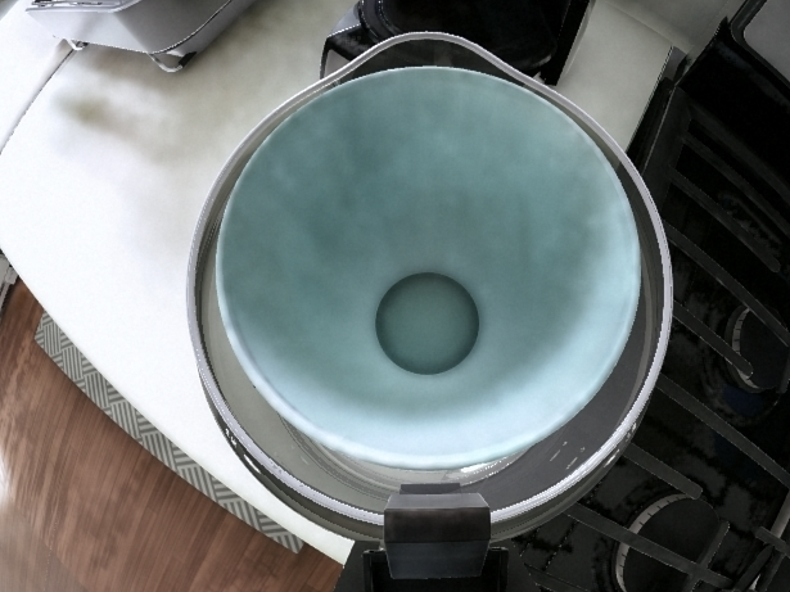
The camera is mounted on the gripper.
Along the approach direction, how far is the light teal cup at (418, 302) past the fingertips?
98 mm.
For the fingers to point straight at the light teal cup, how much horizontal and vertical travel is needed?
Left by 5 mm, up by 92 mm.
